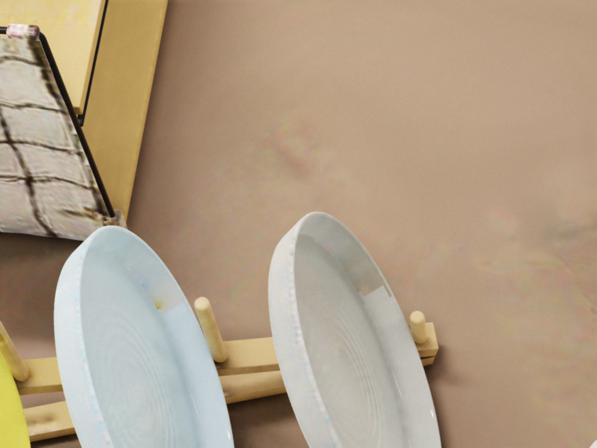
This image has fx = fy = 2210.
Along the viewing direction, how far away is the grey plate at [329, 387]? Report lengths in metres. About 1.19 meters
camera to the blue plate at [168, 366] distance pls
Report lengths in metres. About 1.26 meters
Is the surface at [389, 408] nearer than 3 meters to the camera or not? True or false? True
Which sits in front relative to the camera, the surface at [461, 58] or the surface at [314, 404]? The surface at [314, 404]
